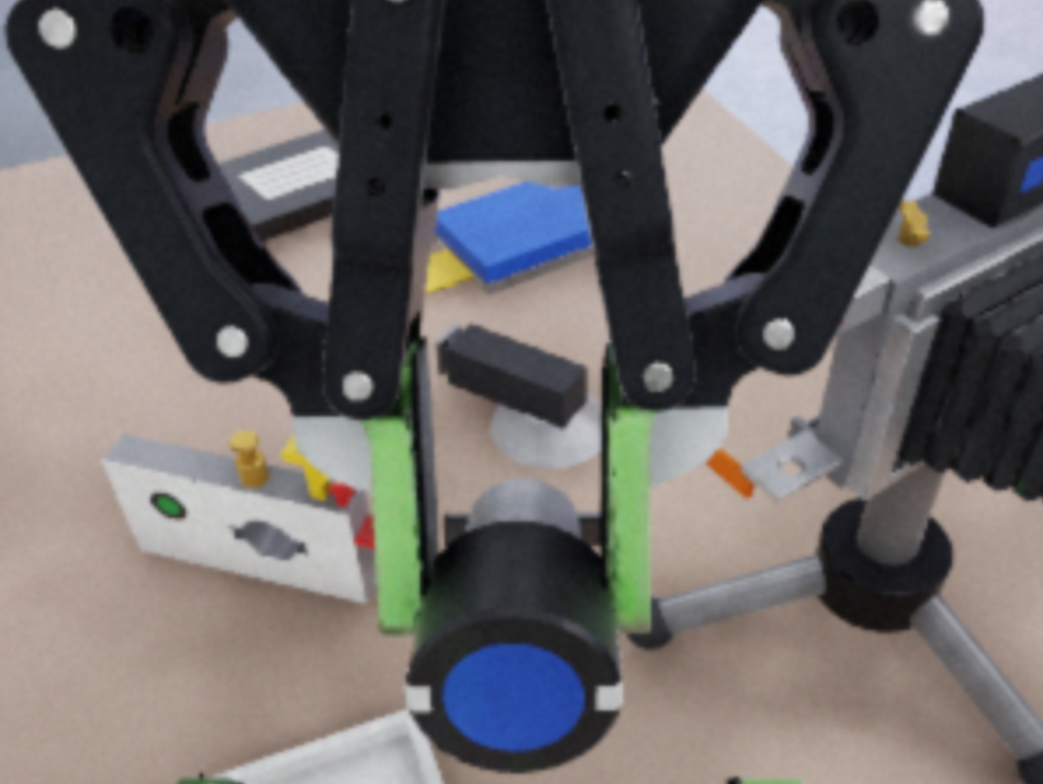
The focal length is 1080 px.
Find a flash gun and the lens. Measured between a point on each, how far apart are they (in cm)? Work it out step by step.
Flash gun: at (540, 386), depth ≈ 48.3 cm
Lens: at (530, 642), depth ≈ 16.3 cm
Difference in the image plane ≈ 6.5 cm
Depth difference = 48.3 - 16.3 = 32.0 cm
Straight-line distance = √(difference in the image plane² + depth difference²) = √(6.5² + 32.0²) = 32.7 cm
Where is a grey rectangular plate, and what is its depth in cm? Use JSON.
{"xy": [173, 519], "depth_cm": 43.6}
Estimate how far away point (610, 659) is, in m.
0.166
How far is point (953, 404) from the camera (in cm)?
29.7
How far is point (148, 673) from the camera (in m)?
0.417
